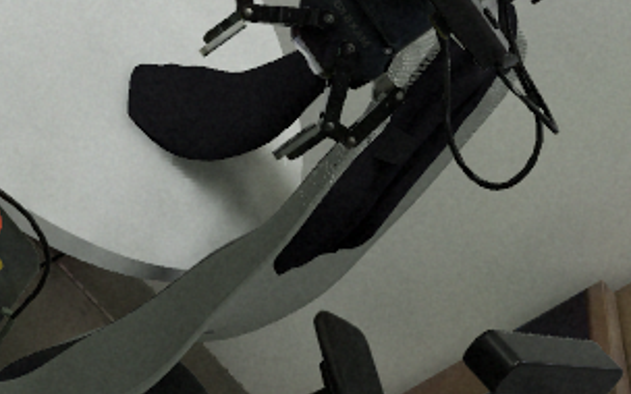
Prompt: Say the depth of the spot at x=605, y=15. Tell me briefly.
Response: Approximately 7.5 ft.

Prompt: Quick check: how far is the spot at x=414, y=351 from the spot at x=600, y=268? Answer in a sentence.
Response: I'd say 1.2 ft.

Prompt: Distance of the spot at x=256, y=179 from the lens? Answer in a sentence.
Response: That's 5.4 ft.

